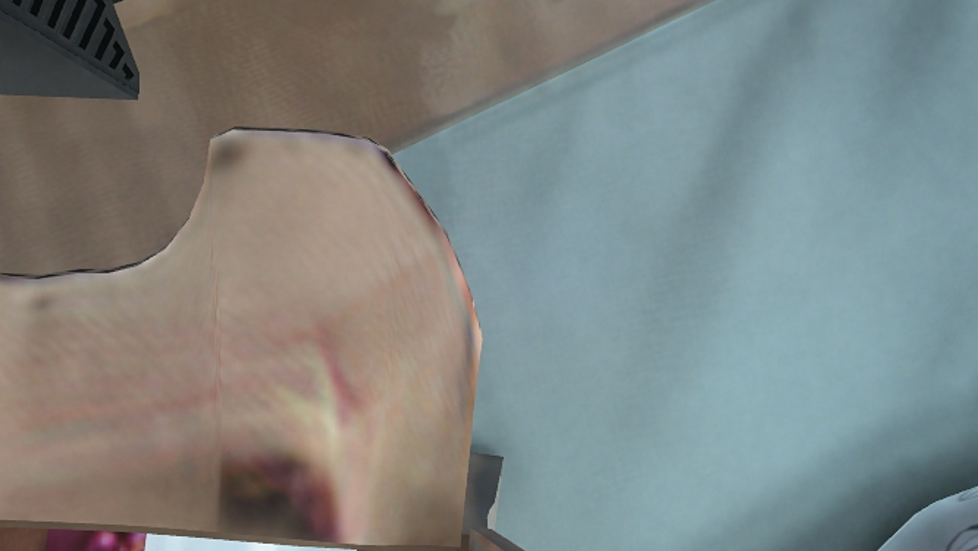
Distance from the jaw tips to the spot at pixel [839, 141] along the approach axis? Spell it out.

one hundred sixteen millimetres

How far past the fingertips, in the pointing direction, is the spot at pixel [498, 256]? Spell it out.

one hundred seven millimetres

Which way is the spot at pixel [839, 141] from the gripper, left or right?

right

